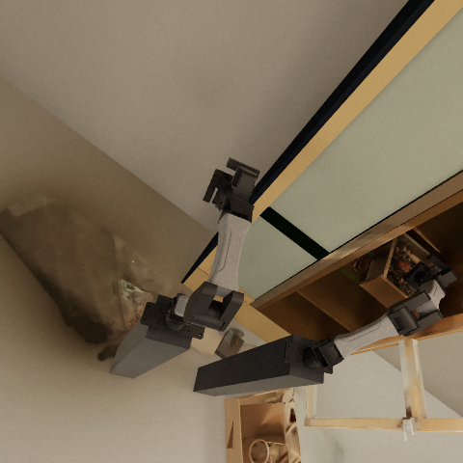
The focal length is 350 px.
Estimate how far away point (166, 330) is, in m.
1.066
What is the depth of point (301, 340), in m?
1.268
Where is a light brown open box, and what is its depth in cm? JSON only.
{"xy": [271, 412], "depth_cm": 212.6}
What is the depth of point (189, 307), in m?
0.748
